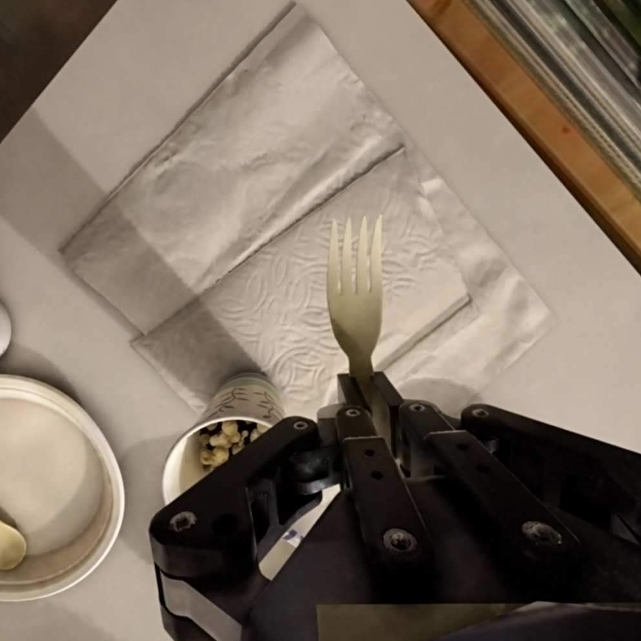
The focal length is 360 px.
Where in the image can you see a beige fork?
[365, 322]

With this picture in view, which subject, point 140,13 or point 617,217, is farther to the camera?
point 617,217

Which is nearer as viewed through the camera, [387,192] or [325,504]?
[387,192]

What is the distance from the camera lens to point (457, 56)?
31.0 centimetres

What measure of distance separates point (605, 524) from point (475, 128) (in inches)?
11.77

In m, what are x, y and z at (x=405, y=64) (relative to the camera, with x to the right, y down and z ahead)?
(0.067, -0.208, 0.288)

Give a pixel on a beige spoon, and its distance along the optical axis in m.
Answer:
(9, 551), 0.321 m

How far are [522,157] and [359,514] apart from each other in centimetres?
33.9

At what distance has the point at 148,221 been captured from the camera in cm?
27.9

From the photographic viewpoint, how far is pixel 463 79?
0.971 feet

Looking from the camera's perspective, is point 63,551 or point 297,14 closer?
point 297,14

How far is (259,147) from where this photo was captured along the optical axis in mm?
283

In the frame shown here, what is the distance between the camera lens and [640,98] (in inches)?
11.90

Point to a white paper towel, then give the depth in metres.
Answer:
(329,133), 0.289 metres

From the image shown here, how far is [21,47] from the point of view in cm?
82.8

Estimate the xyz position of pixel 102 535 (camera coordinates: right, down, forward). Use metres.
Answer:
(-0.205, 0.199, 0.319)

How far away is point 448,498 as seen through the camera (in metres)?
0.088

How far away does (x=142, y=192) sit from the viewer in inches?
10.82

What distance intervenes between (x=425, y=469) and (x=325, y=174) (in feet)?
0.820

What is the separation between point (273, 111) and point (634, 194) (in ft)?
1.096
